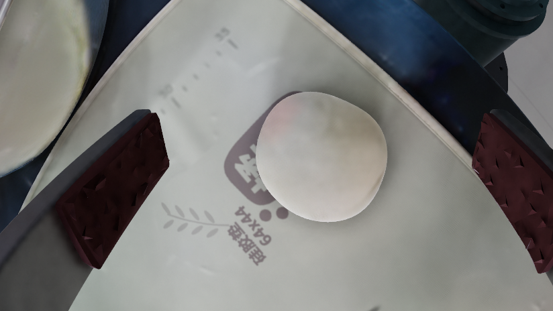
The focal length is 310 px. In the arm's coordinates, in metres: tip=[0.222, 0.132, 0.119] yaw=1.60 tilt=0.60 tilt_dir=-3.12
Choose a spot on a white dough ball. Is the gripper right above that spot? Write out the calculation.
White dough ball: pixel (321, 151)
Going straight down, the gripper lands at: (321, 153)
Offset right in the image: about 0.000 m
Offset up in the image: about 0.001 m
Image right, in the arm's axes = (cos(yaw), sin(yaw)) = (cos(1.60), sin(1.60)) = (-0.029, 1.000)
Image up, in the arm's axes = (-sin(yaw), cos(yaw)) = (-1.000, -0.029)
Move = offset right * image right + offset up * image up = 0.000 * (-0.029, 1.000) + 0.001 * (-1.000, -0.029) = (-0.001, 0.000) m
New position = tip + move = (0.222, 0.132) + (-0.001, 0.000) = (0.221, 0.132) m
Distance to move = sqrt((-0.001)^2 + 0.000^2) = 0.001 m
Lined up (within 0.02 m)? 0.001 < 0.02, so yes
